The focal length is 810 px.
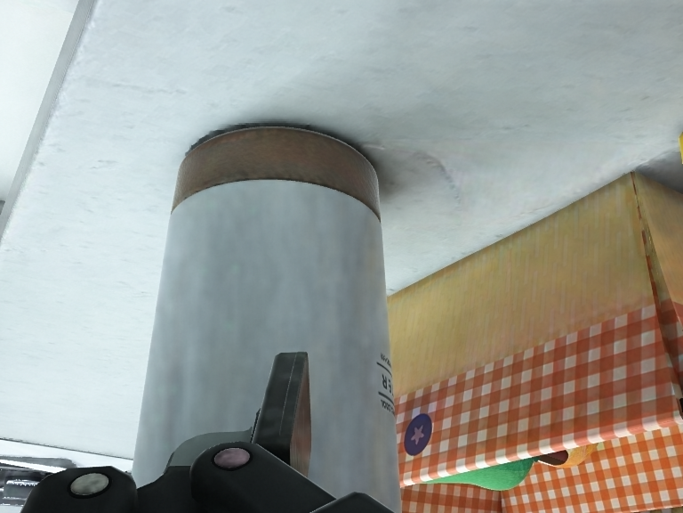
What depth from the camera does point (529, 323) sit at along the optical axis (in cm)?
31.0

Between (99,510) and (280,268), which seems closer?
(99,510)

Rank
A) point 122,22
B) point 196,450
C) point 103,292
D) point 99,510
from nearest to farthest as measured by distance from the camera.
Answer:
point 99,510 → point 196,450 → point 122,22 → point 103,292

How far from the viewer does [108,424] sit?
67.6 cm

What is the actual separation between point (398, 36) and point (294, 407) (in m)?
0.133

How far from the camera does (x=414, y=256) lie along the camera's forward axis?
0.368m

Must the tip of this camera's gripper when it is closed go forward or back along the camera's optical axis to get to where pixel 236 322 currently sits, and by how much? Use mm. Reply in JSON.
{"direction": "forward", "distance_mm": 65}

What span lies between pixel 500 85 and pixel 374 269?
7.1 cm

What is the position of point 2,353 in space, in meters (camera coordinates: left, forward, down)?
(0.209, 0.497, 0.059)

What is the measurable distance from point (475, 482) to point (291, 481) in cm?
28.6

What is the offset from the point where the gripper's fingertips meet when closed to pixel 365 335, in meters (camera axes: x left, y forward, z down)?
(0.029, 0.078, 0.001)

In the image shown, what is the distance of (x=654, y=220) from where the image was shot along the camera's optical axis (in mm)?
287

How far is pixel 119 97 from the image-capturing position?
0.256 m

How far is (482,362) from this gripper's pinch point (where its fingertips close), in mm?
155

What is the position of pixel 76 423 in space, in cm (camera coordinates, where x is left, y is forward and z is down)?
(22.1, 67.2, 13.9)

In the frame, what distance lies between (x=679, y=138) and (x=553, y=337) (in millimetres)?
82

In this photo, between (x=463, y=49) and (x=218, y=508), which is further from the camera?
(x=463, y=49)

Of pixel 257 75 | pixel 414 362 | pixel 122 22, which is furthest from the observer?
pixel 414 362

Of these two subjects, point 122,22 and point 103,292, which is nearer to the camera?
point 122,22

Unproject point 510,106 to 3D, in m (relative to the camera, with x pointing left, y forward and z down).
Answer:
(-0.055, 0.262, -0.049)

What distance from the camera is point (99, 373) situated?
1.768ft

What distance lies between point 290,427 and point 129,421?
0.577 meters

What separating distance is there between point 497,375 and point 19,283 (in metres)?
0.236

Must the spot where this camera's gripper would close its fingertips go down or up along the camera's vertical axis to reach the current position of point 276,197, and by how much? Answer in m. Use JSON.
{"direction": "up", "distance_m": 0.042}

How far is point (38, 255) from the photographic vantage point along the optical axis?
36.6 centimetres

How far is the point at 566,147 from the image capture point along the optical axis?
0.284 m

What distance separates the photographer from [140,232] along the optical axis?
0.345m
